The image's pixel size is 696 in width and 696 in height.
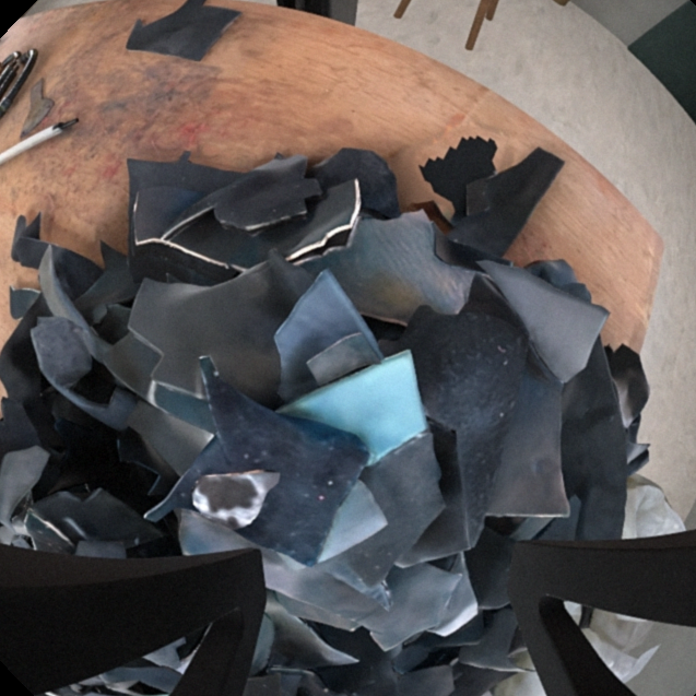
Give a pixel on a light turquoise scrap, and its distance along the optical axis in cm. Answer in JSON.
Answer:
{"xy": [394, 403], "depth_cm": 9.5}

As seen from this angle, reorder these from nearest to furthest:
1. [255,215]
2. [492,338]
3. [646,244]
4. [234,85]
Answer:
[492,338] → [255,215] → [234,85] → [646,244]

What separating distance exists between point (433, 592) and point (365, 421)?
0.320 feet

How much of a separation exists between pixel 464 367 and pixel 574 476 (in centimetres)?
10.5

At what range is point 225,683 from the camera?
0.030 m

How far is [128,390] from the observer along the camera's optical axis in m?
0.171

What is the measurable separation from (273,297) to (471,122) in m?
0.174

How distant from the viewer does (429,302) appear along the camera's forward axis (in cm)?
13.2

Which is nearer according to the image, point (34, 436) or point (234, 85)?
point (34, 436)

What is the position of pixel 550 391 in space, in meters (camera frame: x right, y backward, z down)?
(0.084, -0.119, 0.018)

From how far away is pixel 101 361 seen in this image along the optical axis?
12.7cm

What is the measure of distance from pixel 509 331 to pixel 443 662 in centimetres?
29.3

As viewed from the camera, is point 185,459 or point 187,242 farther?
point 187,242

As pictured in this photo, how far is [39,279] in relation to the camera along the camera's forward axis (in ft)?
0.460

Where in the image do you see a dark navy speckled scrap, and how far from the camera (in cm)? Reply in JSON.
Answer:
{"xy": [314, 455], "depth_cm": 8.8}

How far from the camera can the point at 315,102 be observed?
0.163 metres

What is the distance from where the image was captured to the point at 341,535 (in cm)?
9.7

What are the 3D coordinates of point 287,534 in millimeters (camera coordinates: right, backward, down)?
(-20, -94, 60)

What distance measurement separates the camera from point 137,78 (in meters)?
0.152

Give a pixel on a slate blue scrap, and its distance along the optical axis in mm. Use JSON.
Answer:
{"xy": [303, 343], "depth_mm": 88}

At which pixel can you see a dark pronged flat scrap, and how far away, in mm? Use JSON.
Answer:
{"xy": [191, 32], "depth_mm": 148}
